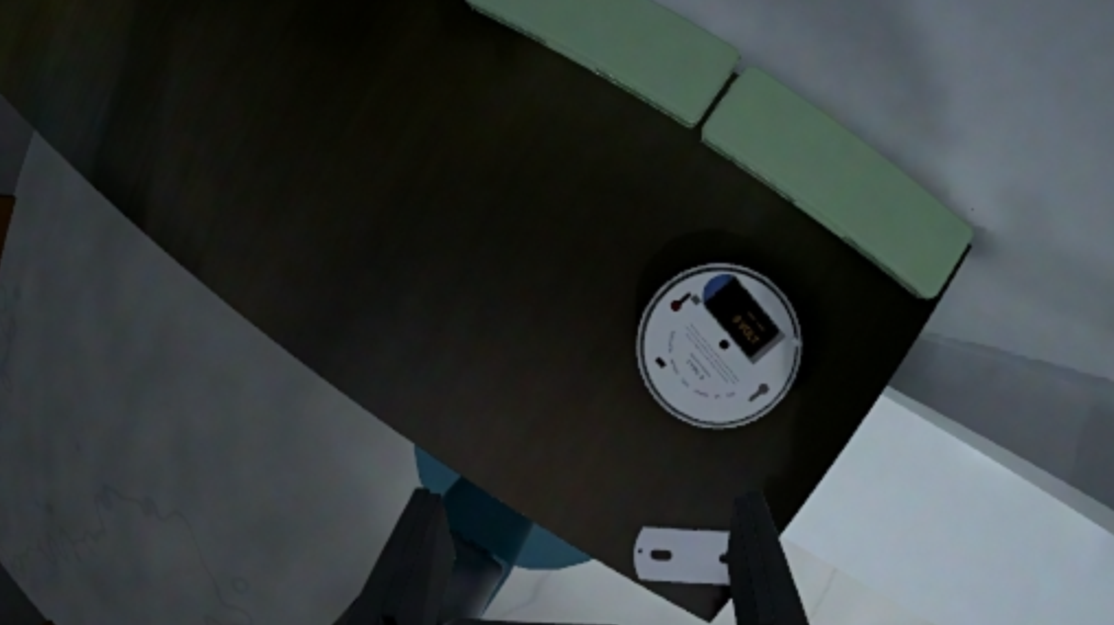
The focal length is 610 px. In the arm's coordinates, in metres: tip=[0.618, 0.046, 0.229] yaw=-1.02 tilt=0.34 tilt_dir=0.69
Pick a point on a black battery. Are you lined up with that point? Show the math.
Black battery: pixel (759, 330)
Spot straight below the gripper: (634, 369)
Offset right in the image ≈ 0.079 m
Offset up in the image ≈ 0.030 m
Image right, in the arm's axes = (cos(yaw), sin(yaw)) = (cos(-1.02), sin(-1.02)) = (0.523, -0.852)
Image up, in the arm's axes = (-sin(yaw), cos(yaw)) = (0.852, 0.523)
Move = offset right * image right + offset up * image up = 0.079 * (0.523, -0.852) + 0.030 * (0.852, 0.523) = (0.067, -0.052) m
Target = tip + move = (0.618, 0.046) + (0.067, -0.052) = (0.685, -0.006) m
Length of the move = sqrt(0.067^2 + (-0.052)^2) = 0.085 m
Lined up (within 0.02 m)? 0.085 >= 0.02, so no
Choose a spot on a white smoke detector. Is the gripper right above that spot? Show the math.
White smoke detector: pixel (674, 345)
Spot straight below the gripper: (634, 369)
Offset right in the image ≈ 0.026 m
Offset up in the image ≈ 0.021 m
Image right, in the arm's axes = (cos(yaw), sin(yaw)) = (cos(-1.02), sin(-1.02)) = (0.523, -0.852)
Image up, in the arm's axes = (-sin(yaw), cos(yaw)) = (0.852, 0.523)
Move = offset right * image right + offset up * image up = 0.026 * (0.523, -0.852) + 0.021 * (0.852, 0.523) = (0.031, -0.011) m
Target = tip + move = (0.618, 0.046) + (0.031, -0.011) = (0.649, 0.035) m
Length of the move = sqrt(0.031^2 + (-0.011)^2) = 0.033 m
Lined up (within 0.02 m)? 0.033 >= 0.02, so no
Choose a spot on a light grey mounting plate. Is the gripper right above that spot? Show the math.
Light grey mounting plate: pixel (707, 564)
Spot straight below the gripper: (634, 369)
Offset right in the image ≈ 0.053 m
Offset up in the image ≈ -0.143 m
Image right, in the arm's axes = (cos(yaw), sin(yaw)) = (cos(-1.02), sin(-1.02)) = (0.523, -0.852)
Image up, in the arm's axes = (-sin(yaw), cos(yaw)) = (0.852, 0.523)
Move = offset right * image right + offset up * image up = 0.053 * (0.523, -0.852) + (-0.143) * (0.852, 0.523) = (-0.094, -0.120) m
Target = tip + move = (0.618, 0.046) + (-0.094, -0.120) = (0.524, -0.074) m
Length of the move = sqrt((-0.094)^2 + (-0.120)^2) = 0.152 m
Lined up (within 0.02 m)? 0.152 >= 0.02, so no
